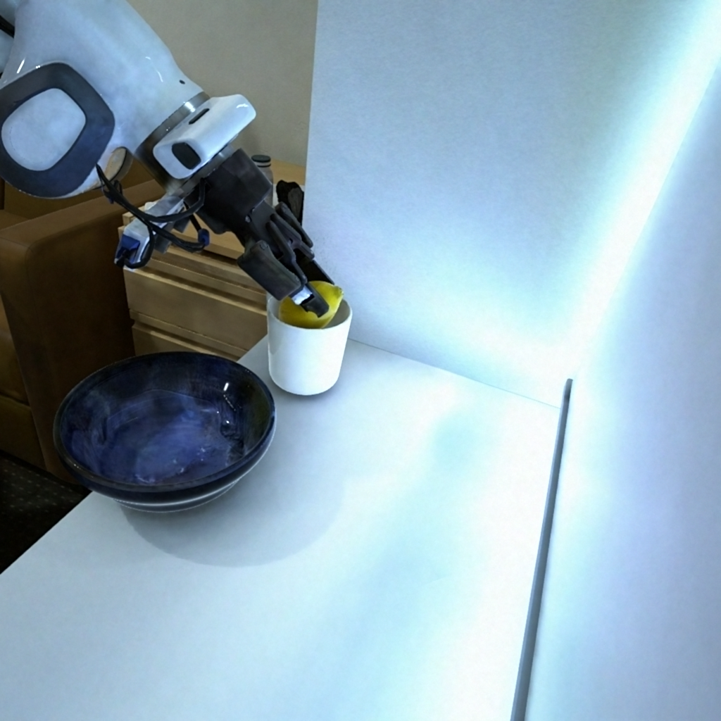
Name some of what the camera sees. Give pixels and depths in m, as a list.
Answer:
- blue bowl [127, 409]: 0.543 m
- white cup [305, 361]: 0.591 m

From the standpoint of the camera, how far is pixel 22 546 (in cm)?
127.2

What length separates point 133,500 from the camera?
0.422 meters

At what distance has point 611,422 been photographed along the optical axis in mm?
371

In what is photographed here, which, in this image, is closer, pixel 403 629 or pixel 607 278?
pixel 403 629

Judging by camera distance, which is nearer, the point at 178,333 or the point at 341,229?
the point at 341,229

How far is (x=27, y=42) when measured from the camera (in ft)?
1.449

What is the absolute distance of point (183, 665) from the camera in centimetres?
38.3

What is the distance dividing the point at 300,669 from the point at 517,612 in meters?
0.178

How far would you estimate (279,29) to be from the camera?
1.514 meters

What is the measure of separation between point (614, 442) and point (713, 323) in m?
0.120

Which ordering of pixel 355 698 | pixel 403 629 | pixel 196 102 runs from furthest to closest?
pixel 196 102 > pixel 403 629 > pixel 355 698

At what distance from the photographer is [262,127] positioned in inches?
65.86

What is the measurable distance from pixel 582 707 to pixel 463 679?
7.03 inches

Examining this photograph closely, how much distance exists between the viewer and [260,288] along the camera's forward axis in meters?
1.018

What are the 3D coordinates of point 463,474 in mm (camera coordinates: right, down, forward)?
(105, 116, 565)

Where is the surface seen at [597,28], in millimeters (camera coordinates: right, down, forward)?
(205, -287, 482)

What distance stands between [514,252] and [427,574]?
0.347 meters
